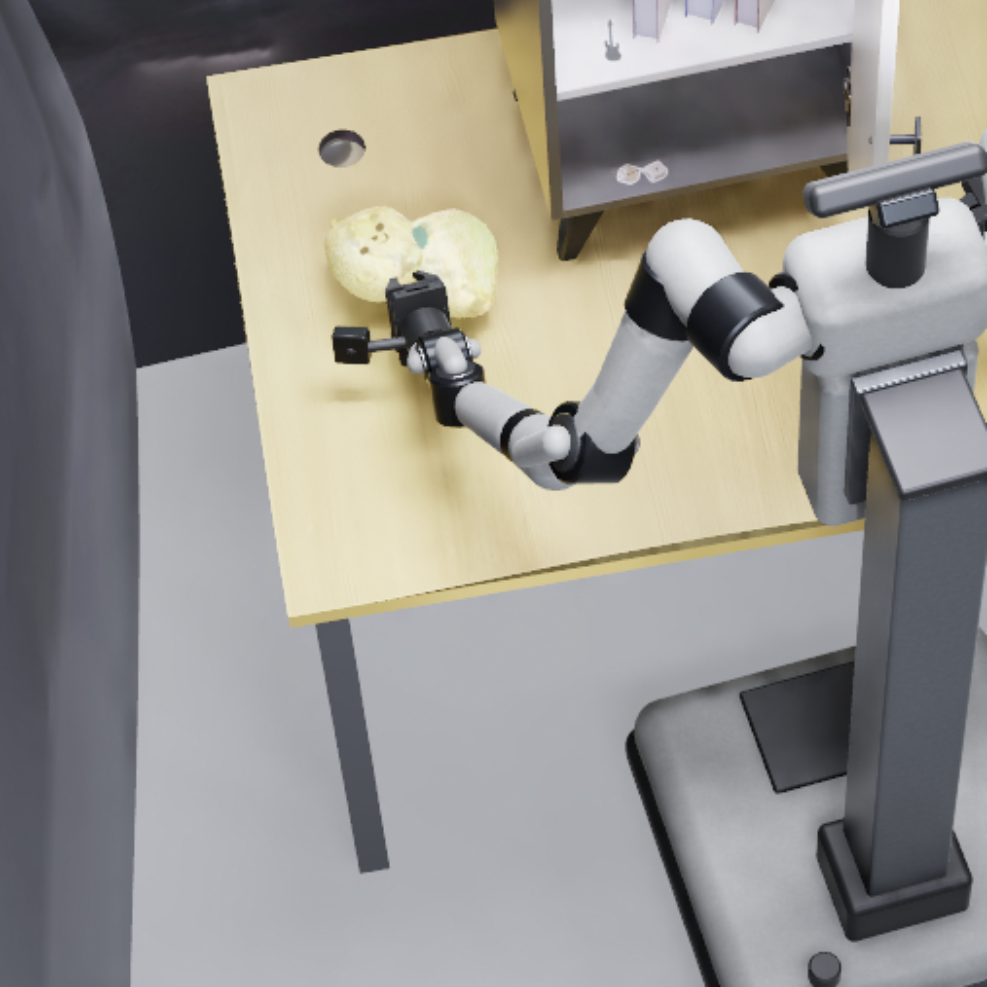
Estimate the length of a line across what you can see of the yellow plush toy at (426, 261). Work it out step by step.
Physical size ~ 20.1 cm
Edge pixels: (327, 259), (496, 264)
Size in pixels = sqrt((496 - 327)**2 + (264 - 259)**2) = 169 px
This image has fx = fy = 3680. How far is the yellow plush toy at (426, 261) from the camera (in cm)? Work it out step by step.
Distance = focal length * physical size / size in pixels = 3680 * 20.1 / 169 = 437.7 cm
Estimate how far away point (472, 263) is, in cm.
433.1
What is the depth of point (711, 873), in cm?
455.8
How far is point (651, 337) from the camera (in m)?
3.75
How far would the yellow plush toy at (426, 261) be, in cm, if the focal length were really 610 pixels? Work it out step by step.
Distance = focal length * physical size / size in pixels = 610 * 20.1 / 169 = 72.6 cm
